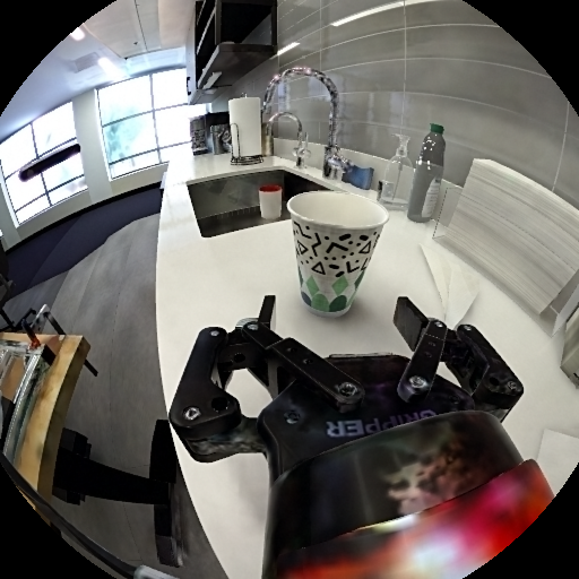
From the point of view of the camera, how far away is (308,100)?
0.735 m

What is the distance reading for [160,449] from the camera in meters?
0.680

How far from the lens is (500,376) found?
0.066m

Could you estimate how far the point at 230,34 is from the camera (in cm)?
82.6

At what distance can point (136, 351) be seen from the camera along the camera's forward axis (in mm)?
1175

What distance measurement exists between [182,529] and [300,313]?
105.9 centimetres

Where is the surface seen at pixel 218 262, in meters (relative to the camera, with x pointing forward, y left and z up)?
(0.323, 0.102, 0.038)

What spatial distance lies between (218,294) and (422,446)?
0.870ft

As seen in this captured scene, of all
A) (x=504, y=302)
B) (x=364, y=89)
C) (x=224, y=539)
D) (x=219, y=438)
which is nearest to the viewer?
(x=219, y=438)

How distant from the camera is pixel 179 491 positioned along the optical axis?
63.0 centimetres

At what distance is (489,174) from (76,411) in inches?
73.66

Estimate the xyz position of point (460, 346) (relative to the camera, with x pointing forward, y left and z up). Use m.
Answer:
(0.102, -0.095, -0.032)

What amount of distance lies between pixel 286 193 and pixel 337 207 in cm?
80.8

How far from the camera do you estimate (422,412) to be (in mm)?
62

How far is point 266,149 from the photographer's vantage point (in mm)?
1107

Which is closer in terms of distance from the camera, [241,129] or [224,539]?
[224,539]

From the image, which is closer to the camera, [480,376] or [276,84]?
[480,376]
